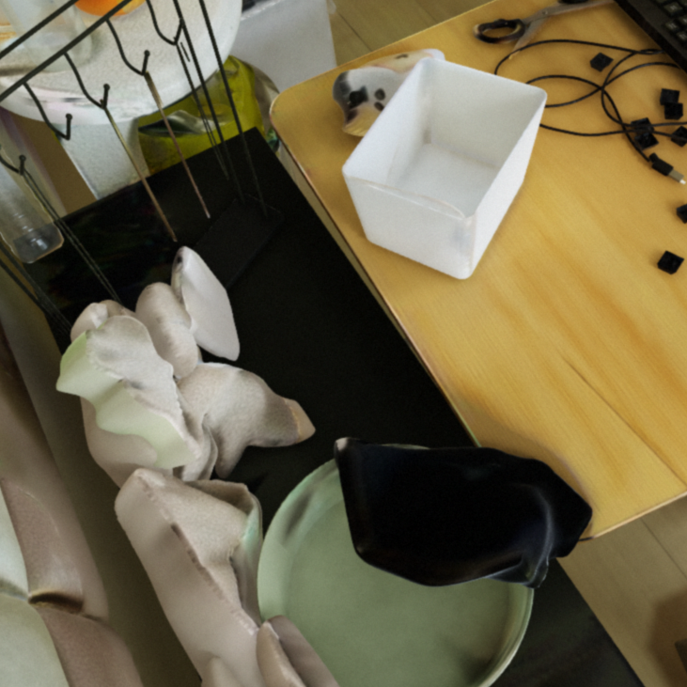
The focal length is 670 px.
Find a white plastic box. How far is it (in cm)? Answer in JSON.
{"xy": [434, 184], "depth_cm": 66.5}
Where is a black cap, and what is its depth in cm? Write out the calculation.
Pixel: (388, 505)
Edge pixels: (345, 509), (587, 526)
Size in pixels = √((587 − 345)² + (526 − 509)²) = 243 px
Real size ≈ 18.8 cm
Depth = focal length × real size ÷ size in pixels = 670 × 18.8 ÷ 243 = 51.8 cm
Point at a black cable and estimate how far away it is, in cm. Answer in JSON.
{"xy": [665, 169], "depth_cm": 64.6}
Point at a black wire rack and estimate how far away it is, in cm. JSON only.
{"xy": [252, 226], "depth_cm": 74.9}
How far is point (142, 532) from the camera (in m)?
0.52
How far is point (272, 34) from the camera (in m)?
1.25
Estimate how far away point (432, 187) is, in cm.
66.4
